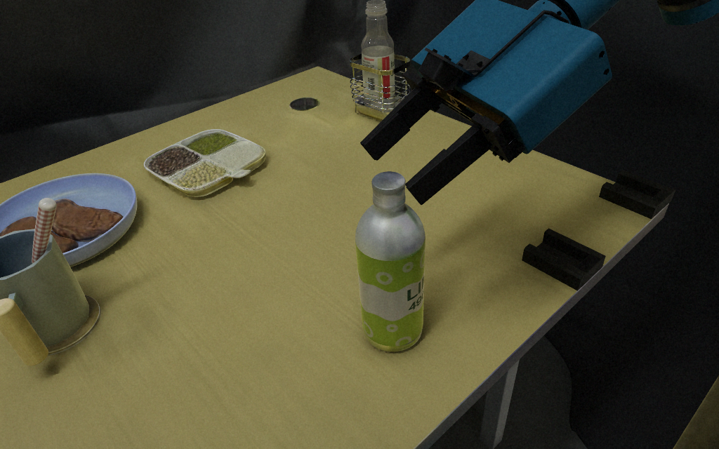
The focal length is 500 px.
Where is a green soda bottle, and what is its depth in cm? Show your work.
Position in the image: (382, 250)
Edge pixels: (358, 277), (423, 277)
Span in the image = 423 − 358 = 65 px
Physical span ≈ 6.3 cm
Depth = focal length × physical span / span in the image = 500 × 6.3 / 65 = 48.5 cm
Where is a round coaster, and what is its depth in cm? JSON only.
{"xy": [95, 315], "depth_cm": 58.9}
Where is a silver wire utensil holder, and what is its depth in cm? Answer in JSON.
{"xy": [378, 114], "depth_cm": 93.5}
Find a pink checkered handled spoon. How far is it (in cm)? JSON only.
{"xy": [39, 231], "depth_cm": 50.0}
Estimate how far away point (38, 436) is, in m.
0.477
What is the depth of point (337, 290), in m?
0.604
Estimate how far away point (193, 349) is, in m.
0.548
